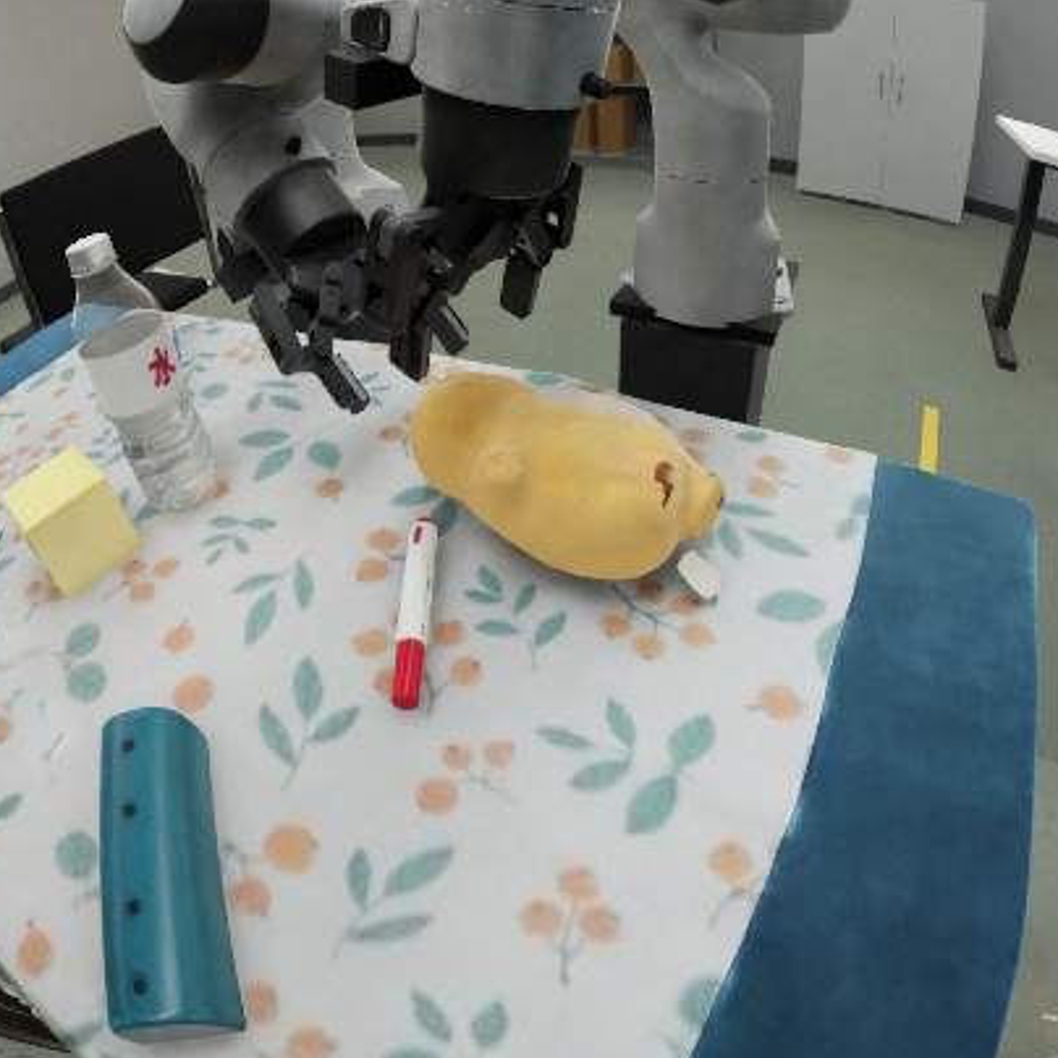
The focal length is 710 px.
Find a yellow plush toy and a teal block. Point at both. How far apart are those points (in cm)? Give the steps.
Yellow plush toy: at (485, 443), depth: about 40.2 cm
Teal block: at (140, 792), depth: about 29.1 cm
Difference in the image plane: about 23.8 cm
Depth difference = 40.2 - 29.1 = 11.1 cm
Total distance = sqrt(difference in the image plane^2 + depth difference^2) = sqrt(23.8^2 + 11.1^2) = 26.3 cm
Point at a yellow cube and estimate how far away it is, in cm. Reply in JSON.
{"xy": [87, 535], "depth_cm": 44.9}
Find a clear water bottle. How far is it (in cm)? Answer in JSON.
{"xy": [100, 323], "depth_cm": 40.1}
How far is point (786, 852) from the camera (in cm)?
27.8
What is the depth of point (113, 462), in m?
0.584
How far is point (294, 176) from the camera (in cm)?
42.9
